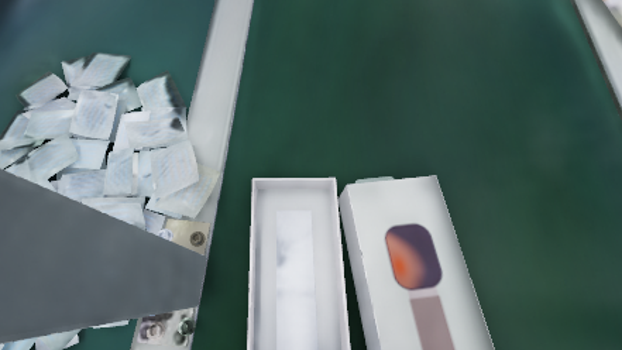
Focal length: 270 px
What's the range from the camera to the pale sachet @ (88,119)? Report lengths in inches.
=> 10.0
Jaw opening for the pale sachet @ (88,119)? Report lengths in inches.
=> 1.5
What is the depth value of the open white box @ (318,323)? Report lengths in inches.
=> 7.9
